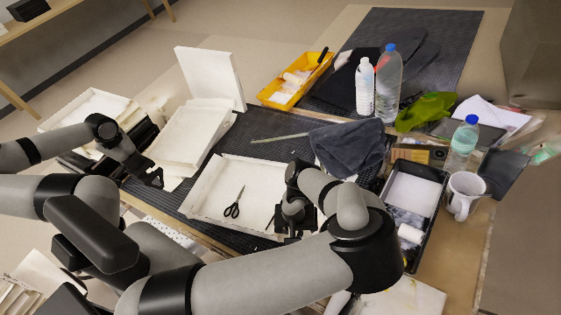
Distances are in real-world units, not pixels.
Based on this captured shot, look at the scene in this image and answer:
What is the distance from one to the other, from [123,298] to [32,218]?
0.30 m

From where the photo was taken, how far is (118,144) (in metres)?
0.82

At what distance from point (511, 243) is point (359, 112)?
3.590 ft

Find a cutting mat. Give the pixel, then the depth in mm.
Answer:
(384, 24), 1528 mm

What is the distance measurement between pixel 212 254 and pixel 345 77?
126.7 cm

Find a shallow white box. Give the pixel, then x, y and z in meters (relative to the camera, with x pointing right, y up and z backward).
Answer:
[265,179], at (-0.053, -0.078, -1.023)

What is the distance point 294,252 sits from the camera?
1.061 ft

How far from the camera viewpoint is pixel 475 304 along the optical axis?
2.179 feet

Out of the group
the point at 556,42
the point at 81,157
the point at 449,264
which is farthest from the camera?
the point at 81,157

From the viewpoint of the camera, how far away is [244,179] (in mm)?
1043

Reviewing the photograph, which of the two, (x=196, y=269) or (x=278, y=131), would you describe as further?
(x=278, y=131)

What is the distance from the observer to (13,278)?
4.220 feet

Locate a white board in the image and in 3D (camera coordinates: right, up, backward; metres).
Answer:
[216,70], at (-0.262, 0.360, -1.212)

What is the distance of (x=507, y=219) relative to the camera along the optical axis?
153.9 centimetres

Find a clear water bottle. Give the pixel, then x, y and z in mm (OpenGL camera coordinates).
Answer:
[387, 77], at (337, 252, -922)

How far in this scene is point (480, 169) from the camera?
0.78 m

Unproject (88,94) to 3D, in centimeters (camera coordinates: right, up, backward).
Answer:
(-83.7, 27.3, -127.7)

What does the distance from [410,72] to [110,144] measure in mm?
1137

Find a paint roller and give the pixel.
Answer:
(298, 79)

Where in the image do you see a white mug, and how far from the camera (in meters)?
(472, 185), 0.793 meters

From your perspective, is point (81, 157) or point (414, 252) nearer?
point (414, 252)

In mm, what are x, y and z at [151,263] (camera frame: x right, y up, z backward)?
(-208, -171, -472)

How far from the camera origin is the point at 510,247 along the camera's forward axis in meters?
1.45
